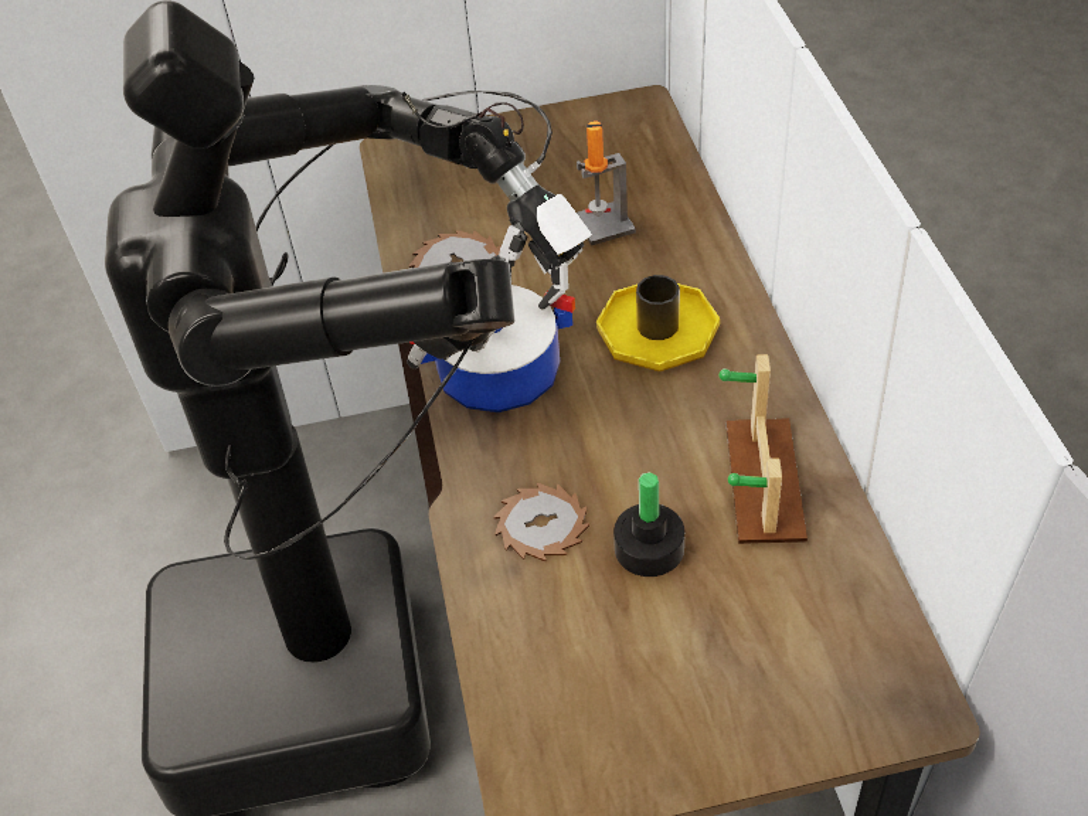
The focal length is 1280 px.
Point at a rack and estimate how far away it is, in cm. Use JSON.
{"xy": [771, 493], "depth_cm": 164.0}
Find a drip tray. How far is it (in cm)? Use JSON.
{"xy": [684, 329], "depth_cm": 197.5}
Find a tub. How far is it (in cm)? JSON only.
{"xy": [463, 383], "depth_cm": 185.9}
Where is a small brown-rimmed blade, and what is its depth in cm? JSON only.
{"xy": [510, 523], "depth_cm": 174.7}
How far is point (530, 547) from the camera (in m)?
1.718
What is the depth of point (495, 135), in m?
1.829
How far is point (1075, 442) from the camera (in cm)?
274.7
